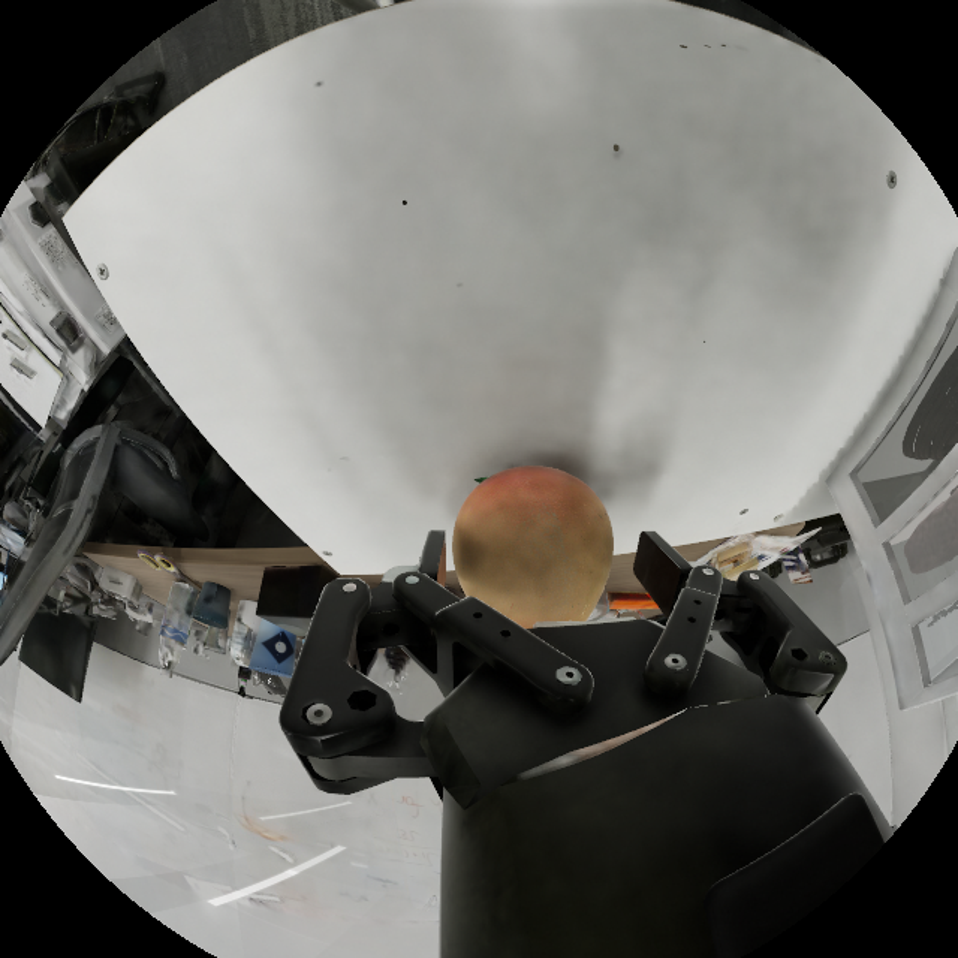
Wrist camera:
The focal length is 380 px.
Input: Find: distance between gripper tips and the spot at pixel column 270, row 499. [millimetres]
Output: About 153 mm
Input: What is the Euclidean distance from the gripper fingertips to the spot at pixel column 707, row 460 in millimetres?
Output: About 99 mm
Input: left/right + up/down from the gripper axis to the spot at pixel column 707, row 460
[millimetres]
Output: Right 92 mm / up 35 mm
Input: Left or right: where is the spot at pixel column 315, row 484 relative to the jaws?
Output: Left
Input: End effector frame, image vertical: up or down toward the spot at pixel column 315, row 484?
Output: Up
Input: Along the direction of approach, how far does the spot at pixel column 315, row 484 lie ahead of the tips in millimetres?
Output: About 23 mm
